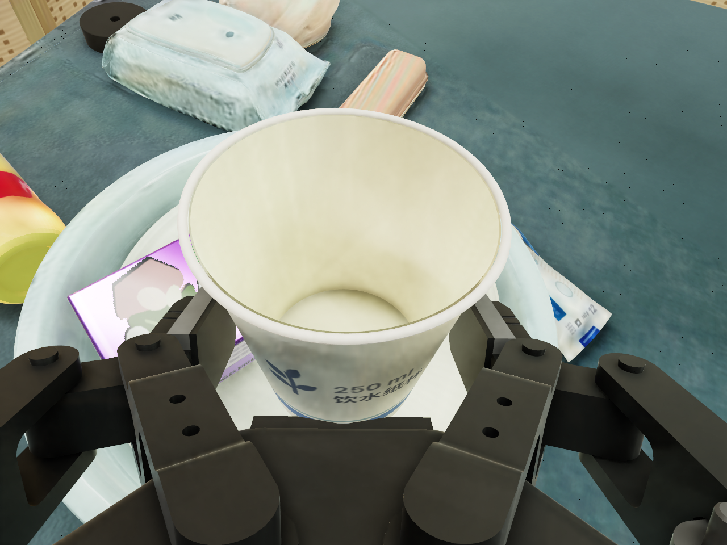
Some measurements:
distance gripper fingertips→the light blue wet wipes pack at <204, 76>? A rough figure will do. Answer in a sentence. I'd put it at 14 inches.
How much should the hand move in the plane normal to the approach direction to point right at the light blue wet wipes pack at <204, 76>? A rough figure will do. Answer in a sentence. Move 5 inches left and 3 inches up.
